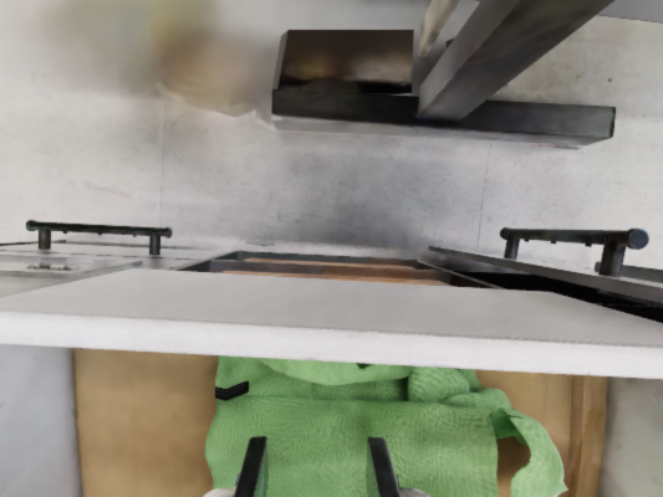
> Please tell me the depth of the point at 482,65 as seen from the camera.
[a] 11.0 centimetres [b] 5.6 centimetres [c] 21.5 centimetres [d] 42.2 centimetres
[d]
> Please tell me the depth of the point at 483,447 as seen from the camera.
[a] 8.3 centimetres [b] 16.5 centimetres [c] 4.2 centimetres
[b]
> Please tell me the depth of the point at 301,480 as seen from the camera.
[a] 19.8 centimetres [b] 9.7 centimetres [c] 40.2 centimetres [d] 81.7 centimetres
[a]
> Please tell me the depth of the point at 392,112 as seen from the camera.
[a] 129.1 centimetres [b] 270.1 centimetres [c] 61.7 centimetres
[c]
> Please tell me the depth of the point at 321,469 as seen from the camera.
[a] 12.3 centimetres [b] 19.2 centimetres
[b]
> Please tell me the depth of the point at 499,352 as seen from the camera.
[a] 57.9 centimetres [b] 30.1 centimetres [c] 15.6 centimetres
[c]
